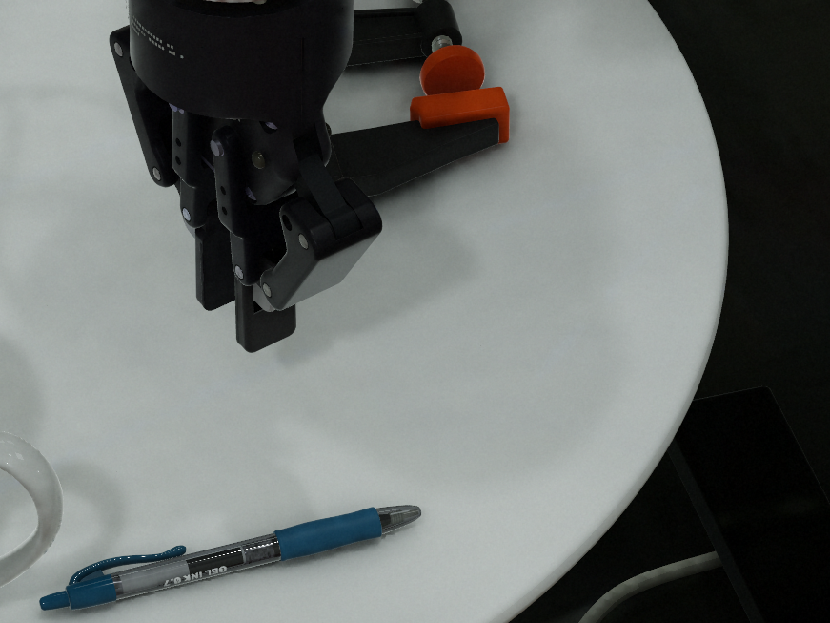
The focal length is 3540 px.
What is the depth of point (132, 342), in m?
1.353
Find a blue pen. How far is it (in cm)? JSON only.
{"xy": [151, 577], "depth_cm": 125.7}
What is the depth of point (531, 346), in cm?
135.1
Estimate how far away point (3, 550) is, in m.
1.279
